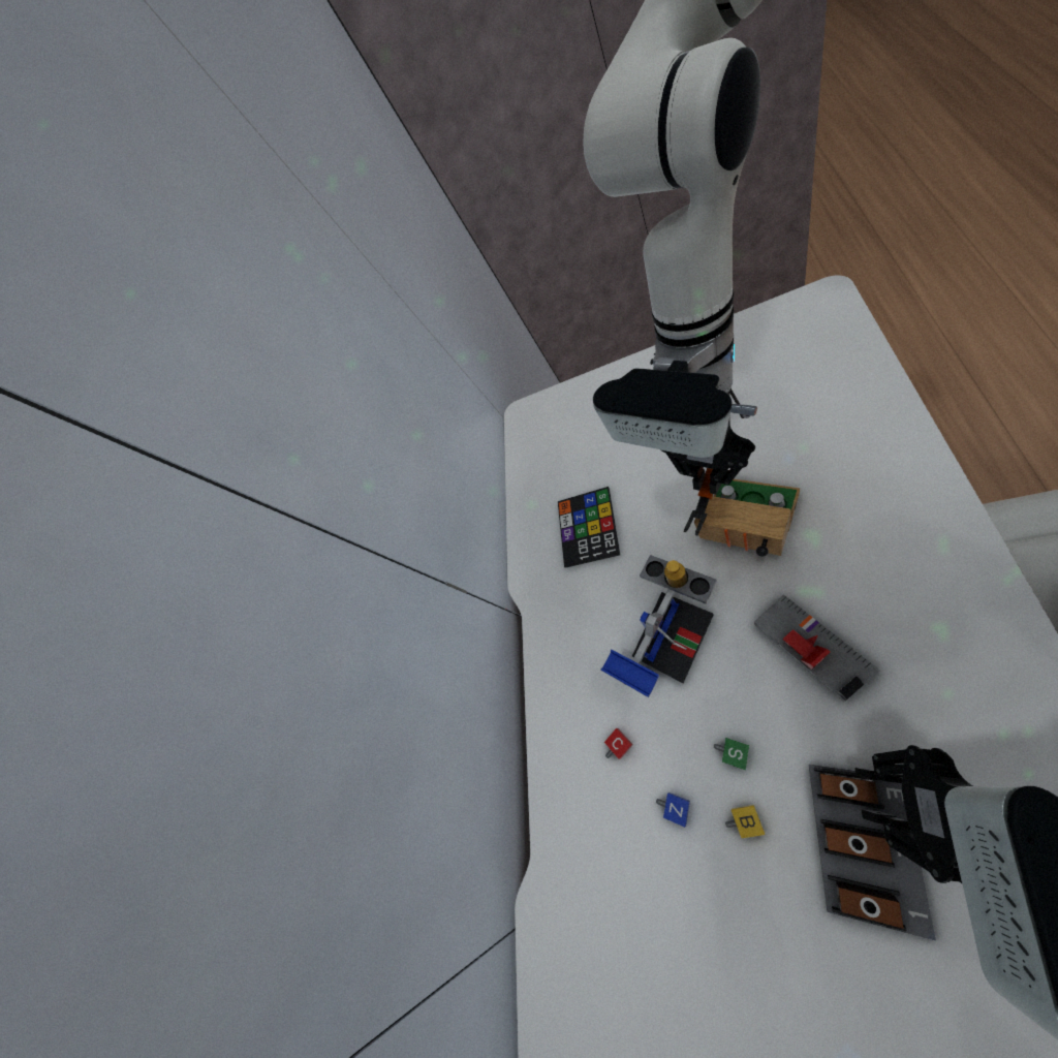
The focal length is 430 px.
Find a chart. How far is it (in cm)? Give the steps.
Position in the image: (589, 545)
Opposite edges: (561, 531), (614, 522)
Apparent size = √((614 − 561)² + (531 − 522)²) = 54 px
True size ≈ 8.9 cm
Depth = focal length × true size / apparent size = 430 × 8.9 / 54 = 70.9 cm
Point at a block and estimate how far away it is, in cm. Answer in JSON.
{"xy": [853, 905], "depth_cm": 38.7}
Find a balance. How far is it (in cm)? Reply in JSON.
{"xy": [668, 621], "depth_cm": 56.6}
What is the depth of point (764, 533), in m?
0.497
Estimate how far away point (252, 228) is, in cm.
42.4
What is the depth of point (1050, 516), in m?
0.761
